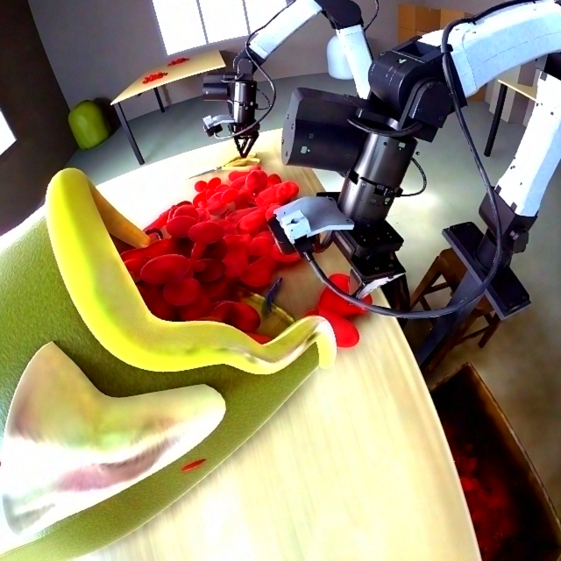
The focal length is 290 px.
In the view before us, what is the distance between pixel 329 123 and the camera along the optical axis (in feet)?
0.688

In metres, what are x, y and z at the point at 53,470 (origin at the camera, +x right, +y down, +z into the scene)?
(-0.171, 0.143, 0.133)

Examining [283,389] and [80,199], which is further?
[283,389]

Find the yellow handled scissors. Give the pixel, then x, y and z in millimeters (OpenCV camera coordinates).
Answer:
[232, 165], at (-129, -311, 724)

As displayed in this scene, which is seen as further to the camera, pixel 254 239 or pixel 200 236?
pixel 254 239

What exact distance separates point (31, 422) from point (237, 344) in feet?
0.606

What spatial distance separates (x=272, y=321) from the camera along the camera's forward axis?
1.413 ft

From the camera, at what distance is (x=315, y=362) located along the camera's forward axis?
12.65 inches

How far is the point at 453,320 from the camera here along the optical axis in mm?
550

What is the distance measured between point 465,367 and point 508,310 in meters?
0.315

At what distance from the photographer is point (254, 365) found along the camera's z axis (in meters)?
0.234

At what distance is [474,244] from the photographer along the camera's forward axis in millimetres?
447

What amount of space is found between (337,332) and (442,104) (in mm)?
290

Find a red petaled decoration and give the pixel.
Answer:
(170, 270)

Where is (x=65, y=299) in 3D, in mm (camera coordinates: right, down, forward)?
(-173, 15, 185)

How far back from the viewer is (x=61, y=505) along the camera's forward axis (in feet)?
0.396

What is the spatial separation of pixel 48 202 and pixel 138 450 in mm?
229

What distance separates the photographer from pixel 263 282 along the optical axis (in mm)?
460

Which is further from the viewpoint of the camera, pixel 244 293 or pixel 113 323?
pixel 244 293
